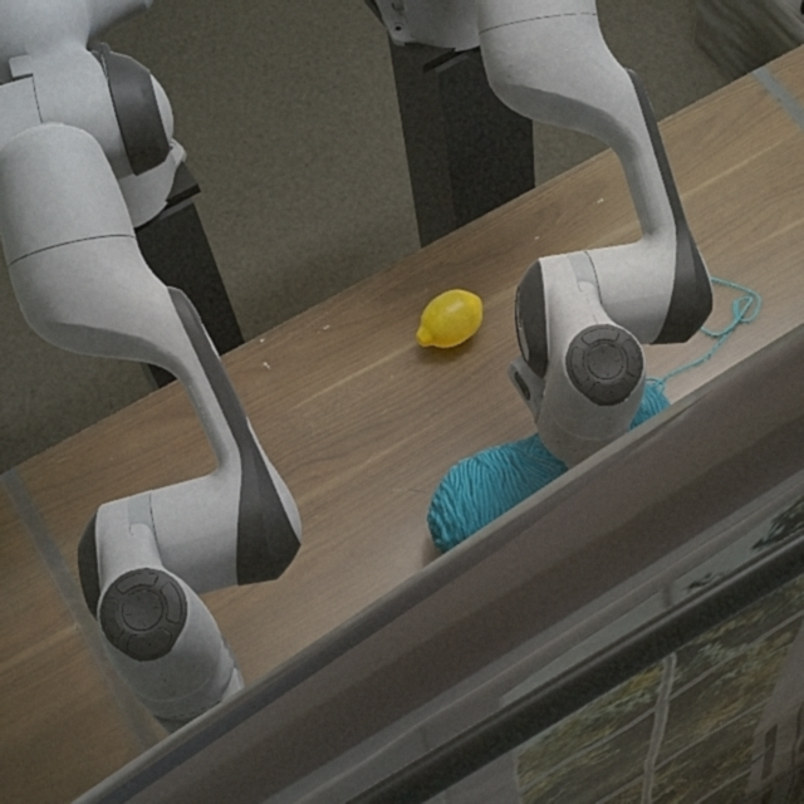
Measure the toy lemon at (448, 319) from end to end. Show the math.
Actual size ~ 6.9 cm
Endpoints: (421, 319), (481, 319)
Size in the image = 481 - 421 = 60 px
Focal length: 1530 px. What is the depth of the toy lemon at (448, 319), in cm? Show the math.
Depth = focal length * actual size / size in the image = 1530 * 6.9 / 60 = 175.9 cm
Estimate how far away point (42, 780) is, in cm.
157.5
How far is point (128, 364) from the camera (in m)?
2.848
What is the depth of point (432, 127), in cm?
212.8
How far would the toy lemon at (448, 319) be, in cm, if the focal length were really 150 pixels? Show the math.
Depth = focal length * actual size / size in the image = 150 * 6.9 / 60 = 17.2 cm
